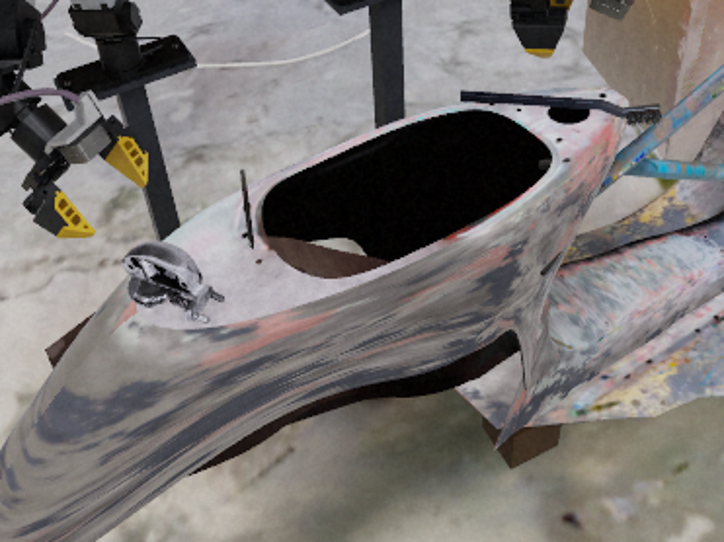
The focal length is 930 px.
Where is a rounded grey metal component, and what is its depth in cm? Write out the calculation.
Position in the image: (155, 266)
Edges: (121, 263), (224, 296)
Size in pixels = √((224 - 121)² + (296 - 263)²) = 108 px
Actual size ≈ 13.0 cm
Depth = focal length · actual size / size in pixels = 930 · 13.0 / 108 = 111.9 cm
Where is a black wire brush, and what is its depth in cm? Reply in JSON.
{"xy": [650, 116], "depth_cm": 112.6}
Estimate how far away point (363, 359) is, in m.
1.071
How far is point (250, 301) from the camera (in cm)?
103.4
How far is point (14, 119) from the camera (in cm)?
103.6
